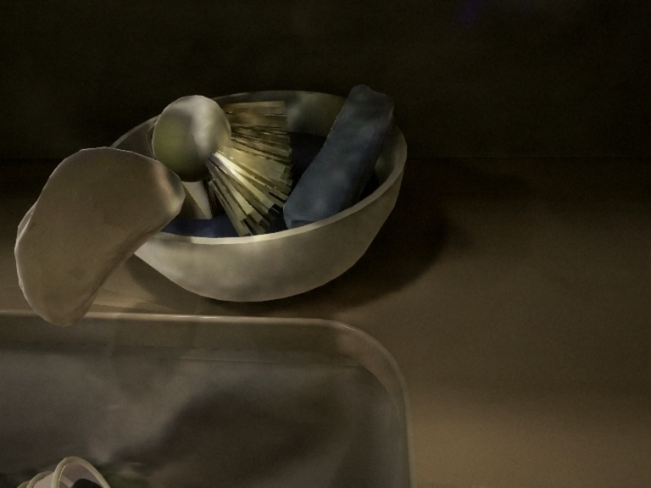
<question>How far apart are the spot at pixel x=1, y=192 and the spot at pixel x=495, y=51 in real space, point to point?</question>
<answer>29.9 centimetres.</answer>
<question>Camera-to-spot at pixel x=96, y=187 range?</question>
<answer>8.9 centimetres.</answer>
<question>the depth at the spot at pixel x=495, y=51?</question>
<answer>22.3 centimetres.</answer>
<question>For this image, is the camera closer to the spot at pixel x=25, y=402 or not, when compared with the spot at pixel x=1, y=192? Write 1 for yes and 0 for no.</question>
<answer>1</answer>
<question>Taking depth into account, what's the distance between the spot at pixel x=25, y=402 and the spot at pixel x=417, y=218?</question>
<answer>22.7 centimetres.</answer>
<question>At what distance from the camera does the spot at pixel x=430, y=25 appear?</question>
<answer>21.8 centimetres.</answer>
